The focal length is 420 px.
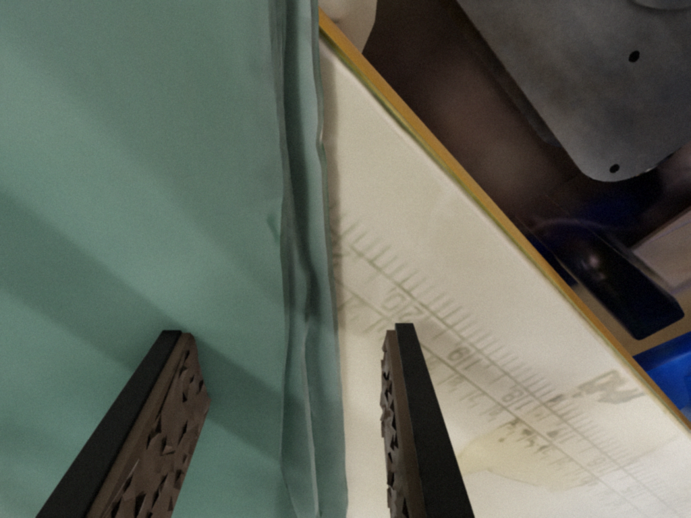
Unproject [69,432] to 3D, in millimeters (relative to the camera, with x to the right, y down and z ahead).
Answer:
(-74, 47, 113)

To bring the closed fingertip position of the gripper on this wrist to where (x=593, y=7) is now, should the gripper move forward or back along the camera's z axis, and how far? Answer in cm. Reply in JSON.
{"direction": "forward", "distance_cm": 35.8}

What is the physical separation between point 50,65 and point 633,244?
2.986 ft

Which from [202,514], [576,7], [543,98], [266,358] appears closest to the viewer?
[266,358]

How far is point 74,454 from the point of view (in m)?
0.12

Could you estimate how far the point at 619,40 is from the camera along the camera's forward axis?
0.48 metres

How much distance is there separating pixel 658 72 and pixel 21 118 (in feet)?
2.09

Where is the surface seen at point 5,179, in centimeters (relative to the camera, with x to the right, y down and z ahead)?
(-5.9, -1.4, 7.2)

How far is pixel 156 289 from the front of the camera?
8.6 cm

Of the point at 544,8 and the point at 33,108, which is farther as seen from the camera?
the point at 544,8

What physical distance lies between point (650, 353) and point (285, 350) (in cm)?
54.2

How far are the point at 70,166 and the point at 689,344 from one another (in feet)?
1.94

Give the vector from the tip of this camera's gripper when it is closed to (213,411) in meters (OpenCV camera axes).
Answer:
(-0.022, 0.013, 0.008)

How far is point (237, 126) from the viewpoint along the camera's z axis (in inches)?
2.69

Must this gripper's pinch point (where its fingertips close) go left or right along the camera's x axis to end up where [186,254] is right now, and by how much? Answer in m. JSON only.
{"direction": "left", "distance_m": 0.019}

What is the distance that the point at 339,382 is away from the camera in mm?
117

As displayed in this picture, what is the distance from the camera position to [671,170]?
714 millimetres

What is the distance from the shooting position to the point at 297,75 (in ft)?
0.23

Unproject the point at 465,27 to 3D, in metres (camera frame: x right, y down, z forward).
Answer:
(0.169, -0.327, 0.590)

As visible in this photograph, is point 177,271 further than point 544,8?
No

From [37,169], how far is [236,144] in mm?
35

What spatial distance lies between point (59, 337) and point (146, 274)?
2.9 centimetres

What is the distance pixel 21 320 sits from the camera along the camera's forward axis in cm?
9.0

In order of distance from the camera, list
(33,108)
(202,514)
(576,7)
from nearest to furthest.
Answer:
(33,108) → (202,514) → (576,7)

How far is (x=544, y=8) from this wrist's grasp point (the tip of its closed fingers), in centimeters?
52.3

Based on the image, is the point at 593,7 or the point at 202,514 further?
the point at 593,7

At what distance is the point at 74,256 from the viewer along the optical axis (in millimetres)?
81
